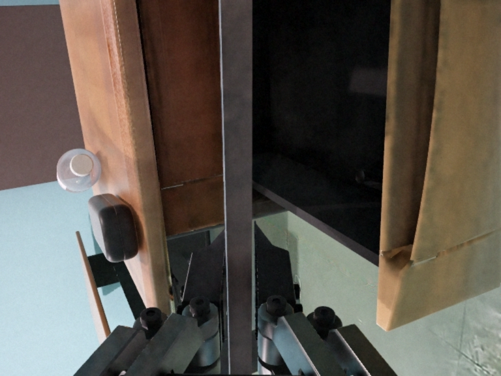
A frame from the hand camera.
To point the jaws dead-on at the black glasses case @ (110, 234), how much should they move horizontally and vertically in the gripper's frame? 146 millimeters left, 157 millimeters down
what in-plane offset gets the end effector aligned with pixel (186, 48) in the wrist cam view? 60 millimeters left, 26 millimeters up
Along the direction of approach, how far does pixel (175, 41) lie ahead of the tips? About 297 millimeters
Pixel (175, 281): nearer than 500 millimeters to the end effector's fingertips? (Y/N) Y
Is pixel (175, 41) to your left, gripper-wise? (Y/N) Y
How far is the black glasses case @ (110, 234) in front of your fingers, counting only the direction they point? About 250 millimeters
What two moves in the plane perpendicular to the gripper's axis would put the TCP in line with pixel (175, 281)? 83 millimeters left, 226 millimeters down
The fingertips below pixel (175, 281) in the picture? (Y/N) N
